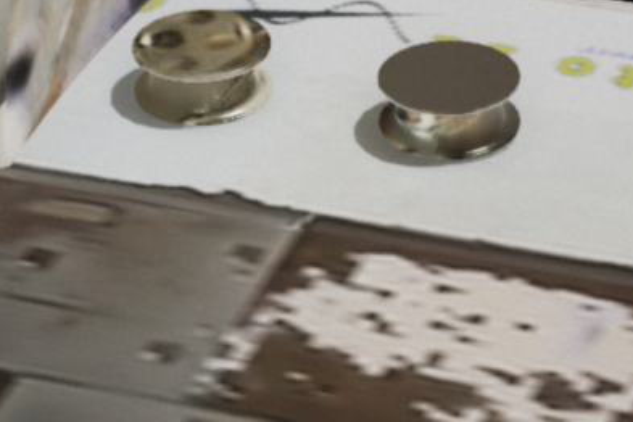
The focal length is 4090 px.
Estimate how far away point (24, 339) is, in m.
0.652
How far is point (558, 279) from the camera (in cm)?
65.9
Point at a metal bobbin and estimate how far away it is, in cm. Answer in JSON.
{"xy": [469, 108], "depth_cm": 68.8}
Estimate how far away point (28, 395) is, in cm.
63.8
